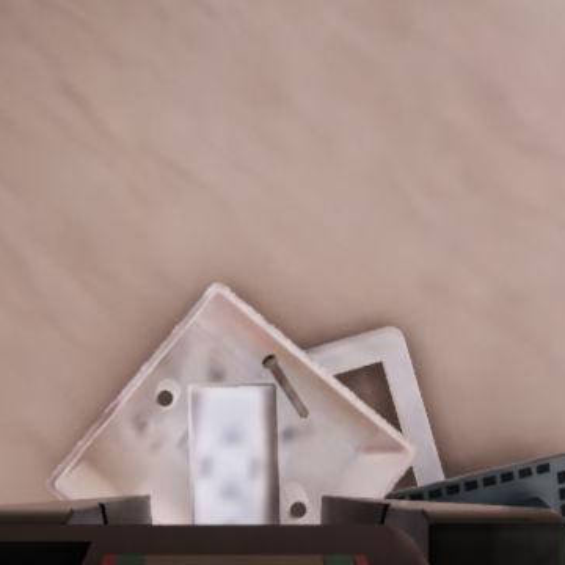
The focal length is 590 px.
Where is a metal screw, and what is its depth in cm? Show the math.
Location: (291, 393)
Edges: (267, 356), (301, 417)
Apparent size = √((301 - 267)² + (417 - 356)²) = 70 px
Physical size ≈ 2.6 cm
Depth = focal length × physical size / apparent size = 590 × 2.6 / 70 = 21.9 cm
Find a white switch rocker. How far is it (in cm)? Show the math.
Location: (231, 496)
Edges: (190, 454), (277, 451)
Apparent size = √((277 - 190)² + (454 - 451)²) = 87 px
Physical size ≈ 3.2 cm
Depth = focal length × physical size / apparent size = 590 × 3.2 / 87 = 21.7 cm
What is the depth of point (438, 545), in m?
0.085
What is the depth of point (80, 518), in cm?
9.2
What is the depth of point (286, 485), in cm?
21.6
